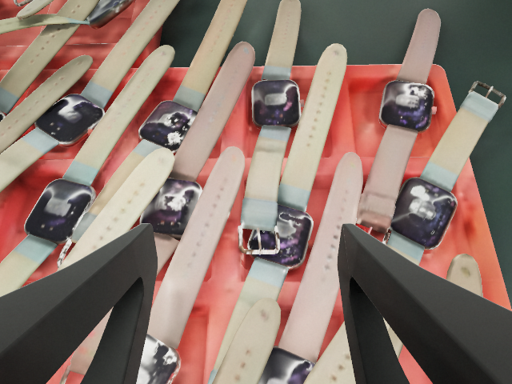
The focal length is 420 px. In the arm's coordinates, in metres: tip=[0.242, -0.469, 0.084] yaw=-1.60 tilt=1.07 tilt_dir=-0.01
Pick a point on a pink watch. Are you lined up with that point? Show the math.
Pink watch: pixel (413, 106)
Where the gripper would land, going straight down: (259, 330)
Offset right in the picture ~ 0.107 m
Offset up in the picture ~ 0.153 m
Picture right, in the arm's axes = (cos(yaw), sin(yaw)) = (cos(-1.60), sin(-1.60)) = (-0.029, -1.000)
Picture up, in the arm's axes = (-sin(yaw), cos(yaw)) = (1.000, -0.029)
Move = offset right * picture right + offset up * picture up = 0.107 * (-0.029, -1.000) + 0.153 * (1.000, -0.029) = (0.150, -0.111) m
Goal = tip + move = (0.242, -0.469) + (0.150, -0.111) = (0.392, -0.580) m
Length of the move = sqrt(0.150**2 + (-0.111)**2) = 0.187 m
Lined up (within 0.02 m)? 0.187 >= 0.02, so no
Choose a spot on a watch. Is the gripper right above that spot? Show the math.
Watch: pixel (97, 18)
Where the gripper would land, going straight down: (259, 330)
Offset right in the picture ~ -0.127 m
Offset up in the picture ~ 0.235 m
Picture right, in the arm's axes = (cos(yaw), sin(yaw)) = (cos(-1.60), sin(-1.60)) = (-0.029, -1.000)
Picture up, in the arm's axes = (-sin(yaw), cos(yaw)) = (1.000, -0.029)
Move = offset right * picture right + offset up * picture up = -0.127 * (-0.029, -1.000) + 0.235 * (1.000, -0.029) = (0.239, 0.120) m
Goal = tip + move = (0.242, -0.469) + (0.239, 0.120) = (0.481, -0.349) m
Length of the move = sqrt(0.239**2 + 0.120**2) = 0.267 m
Lined up (within 0.02 m)? 0.267 >= 0.02, so no
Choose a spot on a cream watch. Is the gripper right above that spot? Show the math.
Cream watch: pixel (318, 103)
Where the gripper would land, going straight down: (259, 330)
Offset right in the picture ~ 0.041 m
Offset up in the picture ~ 0.150 m
Picture right, in the arm's axes = (cos(yaw), sin(yaw)) = (cos(-1.60), sin(-1.60)) = (-0.029, -1.000)
Picture up, in the arm's axes = (-sin(yaw), cos(yaw)) = (1.000, -0.029)
Move = offset right * picture right + offset up * picture up = 0.041 * (-0.029, -1.000) + 0.150 * (1.000, -0.029) = (0.149, -0.045) m
Goal = tip + move = (0.242, -0.469) + (0.149, -0.045) = (0.391, -0.514) m
Length of the move = sqrt(0.149**2 + (-0.045)**2) = 0.156 m
Lined up (within 0.02 m)? 0.156 >= 0.02, so no
